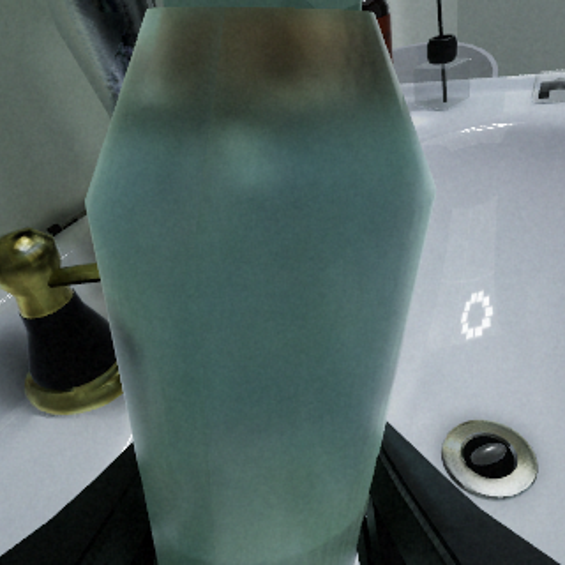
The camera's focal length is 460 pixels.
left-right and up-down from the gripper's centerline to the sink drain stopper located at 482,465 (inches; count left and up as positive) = [-6.0, -7.5]
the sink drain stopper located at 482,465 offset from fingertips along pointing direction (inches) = 6.3
